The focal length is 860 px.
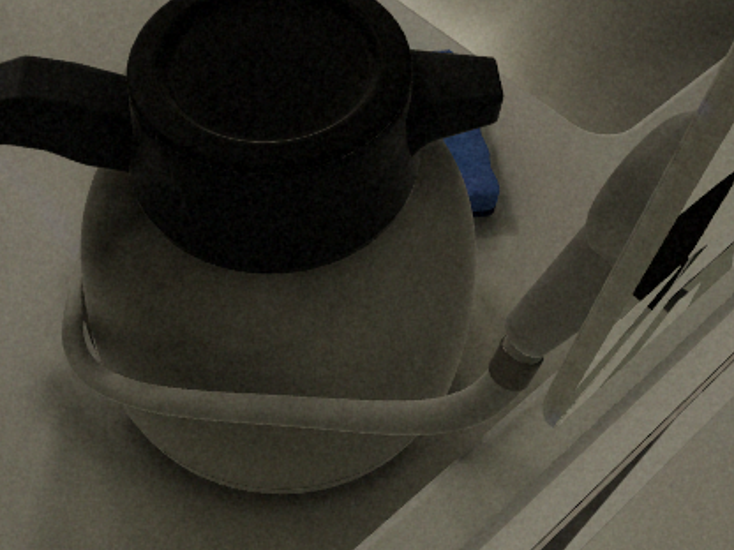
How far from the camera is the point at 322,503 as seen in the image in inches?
14.48

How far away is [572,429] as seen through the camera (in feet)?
0.751

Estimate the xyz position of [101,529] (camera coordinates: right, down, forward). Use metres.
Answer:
(-0.109, 0.104, 0.355)

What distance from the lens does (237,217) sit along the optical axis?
0.257m

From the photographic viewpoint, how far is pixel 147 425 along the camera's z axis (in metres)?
0.343

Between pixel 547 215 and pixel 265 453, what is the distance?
0.207m

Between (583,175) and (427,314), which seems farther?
(583,175)

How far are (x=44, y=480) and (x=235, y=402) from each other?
0.149m

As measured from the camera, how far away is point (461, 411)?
0.213m

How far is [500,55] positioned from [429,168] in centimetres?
44.4

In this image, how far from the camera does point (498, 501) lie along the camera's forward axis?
0.218 metres

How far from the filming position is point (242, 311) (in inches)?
10.98

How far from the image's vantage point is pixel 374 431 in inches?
9.32

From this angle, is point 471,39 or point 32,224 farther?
point 471,39

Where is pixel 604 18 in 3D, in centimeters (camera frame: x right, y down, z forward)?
(20.2, -22.1, 75.0)

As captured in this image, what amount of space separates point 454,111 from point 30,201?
0.265 m

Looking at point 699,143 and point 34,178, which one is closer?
point 699,143
